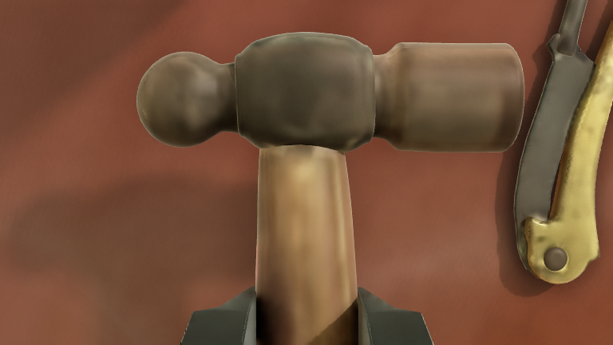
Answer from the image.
What's the distance from my viewpoint to pixel 579,177, in inches? A rough figure will do. Digits only.
9
How distant is pixel 559,84 from the wooden handled hammer at 409,100, in inches? A rough figure will do. Digits only.
4
Tell me how far it is between pixel 359,62 and pixel 295,265. (in inches) A rough figure will do. Digits only.
2
How far back from the lens is the wooden handled hammer at 409,100, in inches? A rough figure will do. Digits only.
6
what depth is pixel 164,61 at
(in inches) A rough figure will do. Digits only.
7
